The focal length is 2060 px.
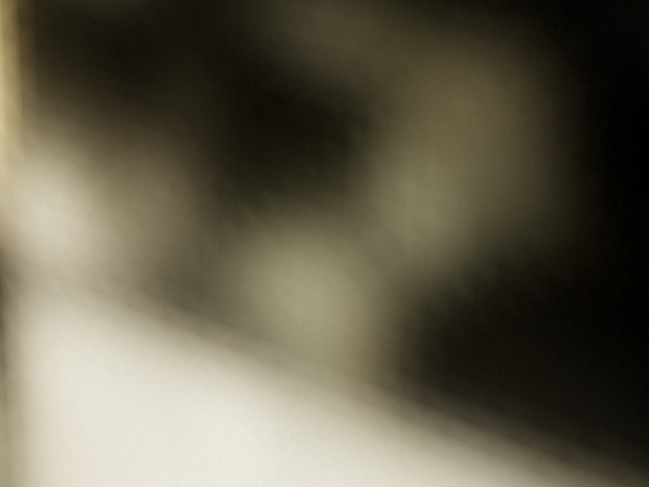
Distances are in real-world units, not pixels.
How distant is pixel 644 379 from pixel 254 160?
16.26 inches

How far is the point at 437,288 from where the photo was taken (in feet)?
5.487

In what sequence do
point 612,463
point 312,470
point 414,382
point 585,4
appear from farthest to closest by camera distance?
point 312,470 > point 414,382 > point 612,463 > point 585,4

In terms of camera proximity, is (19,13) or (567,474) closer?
(567,474)

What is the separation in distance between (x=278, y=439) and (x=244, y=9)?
1.288 feet

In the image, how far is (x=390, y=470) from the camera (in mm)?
1769

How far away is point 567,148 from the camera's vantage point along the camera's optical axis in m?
1.543

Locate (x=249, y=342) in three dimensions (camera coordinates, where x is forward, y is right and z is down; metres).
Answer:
(1.846, -0.067, 0.088)

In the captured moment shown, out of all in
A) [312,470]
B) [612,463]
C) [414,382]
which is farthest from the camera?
[312,470]

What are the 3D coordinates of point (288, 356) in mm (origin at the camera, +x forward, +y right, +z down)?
(1817, -32, 99)

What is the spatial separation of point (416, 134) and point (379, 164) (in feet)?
0.168

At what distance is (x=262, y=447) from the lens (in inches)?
73.77

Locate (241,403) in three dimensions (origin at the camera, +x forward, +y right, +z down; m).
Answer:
(1.877, -0.076, 0.145)

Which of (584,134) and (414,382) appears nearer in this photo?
(584,134)

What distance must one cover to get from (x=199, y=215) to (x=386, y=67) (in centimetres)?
28.1

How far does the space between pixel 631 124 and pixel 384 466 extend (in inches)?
16.79

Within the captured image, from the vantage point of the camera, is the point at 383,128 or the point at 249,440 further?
the point at 249,440

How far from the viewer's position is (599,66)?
150.2 centimetres

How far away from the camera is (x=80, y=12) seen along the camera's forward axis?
1.877 m

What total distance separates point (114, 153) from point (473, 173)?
42.3 centimetres

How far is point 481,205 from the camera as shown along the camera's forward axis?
5.302 ft

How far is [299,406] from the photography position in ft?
5.986

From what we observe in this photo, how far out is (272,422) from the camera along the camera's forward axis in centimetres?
185.5
